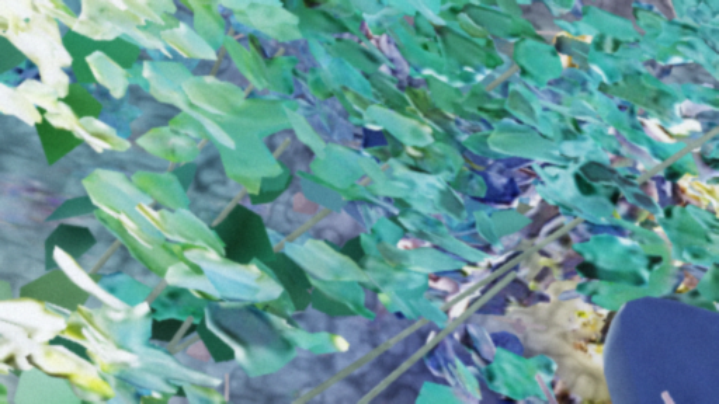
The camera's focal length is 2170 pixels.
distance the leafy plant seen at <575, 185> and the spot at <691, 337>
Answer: About 5.3 cm.
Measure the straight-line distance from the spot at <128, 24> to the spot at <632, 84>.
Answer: It comes to 16.3 cm.
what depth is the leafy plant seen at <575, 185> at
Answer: The leafy plant seen at <575, 185> sits about 56.5 cm away.
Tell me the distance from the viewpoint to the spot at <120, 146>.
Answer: Looks like 52.4 cm.
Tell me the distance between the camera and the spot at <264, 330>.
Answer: The spot at <264, 330> sits about 50.7 cm away.
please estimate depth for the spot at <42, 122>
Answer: Roughly 64.0 cm from the viewpoint.
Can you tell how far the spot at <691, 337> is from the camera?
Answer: The depth is 54.0 cm.
